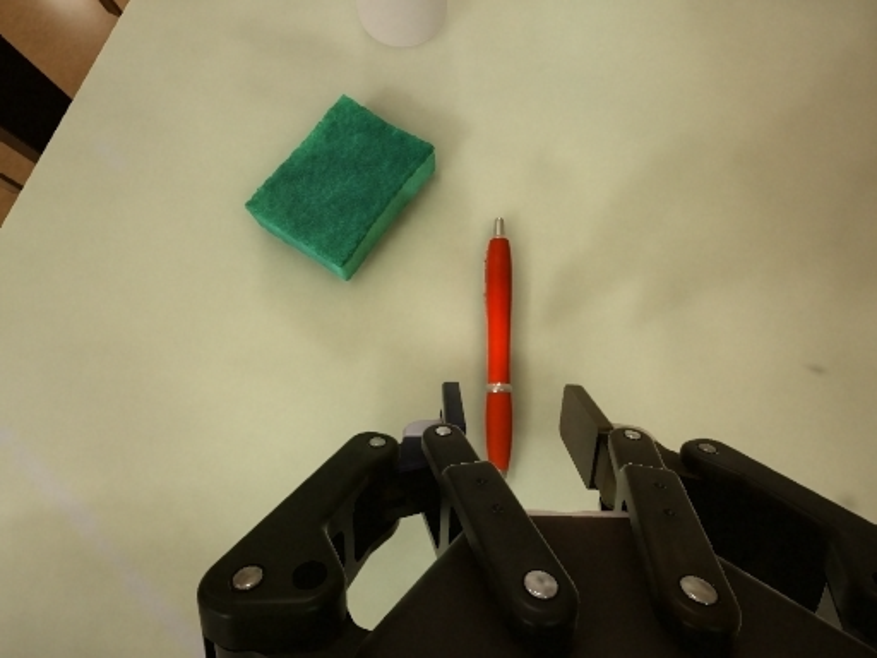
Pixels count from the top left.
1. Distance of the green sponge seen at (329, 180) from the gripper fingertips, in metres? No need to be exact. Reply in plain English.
Measured at the fingertips, my distance to the green sponge seen at (329, 180) is 0.14 m.
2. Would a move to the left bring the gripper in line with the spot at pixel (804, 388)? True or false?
false
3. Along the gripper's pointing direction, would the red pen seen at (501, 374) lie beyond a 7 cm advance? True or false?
false
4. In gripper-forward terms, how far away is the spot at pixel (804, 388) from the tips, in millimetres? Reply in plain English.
Along the tool axis, the spot at pixel (804, 388) sits beyond the tool tip by 45 mm.
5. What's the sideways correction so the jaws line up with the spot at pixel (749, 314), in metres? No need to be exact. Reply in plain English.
With respect to the gripper tips, the lateral displacement of the spot at pixel (749, 314) is 0.14 m to the right.
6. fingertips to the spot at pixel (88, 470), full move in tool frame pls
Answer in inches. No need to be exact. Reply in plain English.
Using the gripper's own axes, the move from the fingertips to the spot at pixel (88, 470) is 8 in to the left, 2 in down and 1 in forward.
